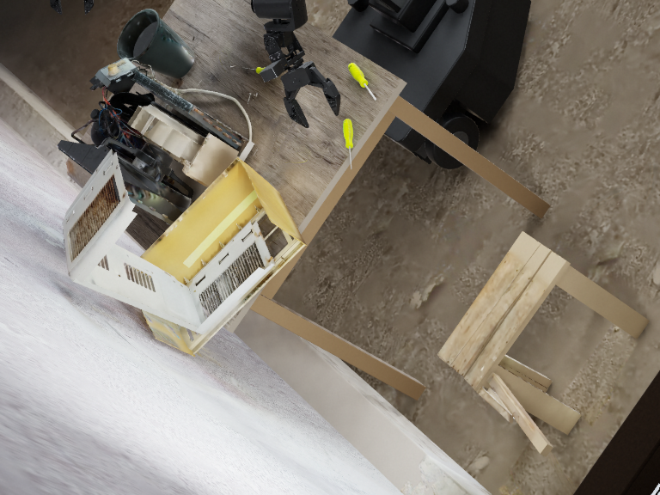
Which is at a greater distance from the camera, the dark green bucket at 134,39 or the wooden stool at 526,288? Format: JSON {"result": "dark green bucket"}
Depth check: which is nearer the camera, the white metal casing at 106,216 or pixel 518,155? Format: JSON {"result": "white metal casing at 106,216"}
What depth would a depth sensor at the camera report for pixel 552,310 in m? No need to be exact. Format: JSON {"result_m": 4.9}
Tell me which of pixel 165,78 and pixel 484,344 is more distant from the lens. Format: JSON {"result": "pixel 165,78"}
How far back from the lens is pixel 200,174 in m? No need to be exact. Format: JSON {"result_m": 4.7}
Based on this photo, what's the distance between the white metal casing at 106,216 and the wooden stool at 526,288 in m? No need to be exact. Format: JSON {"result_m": 1.1}
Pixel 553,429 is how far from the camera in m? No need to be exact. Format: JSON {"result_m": 4.7}
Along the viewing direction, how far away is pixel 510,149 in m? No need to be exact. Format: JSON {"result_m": 5.2}
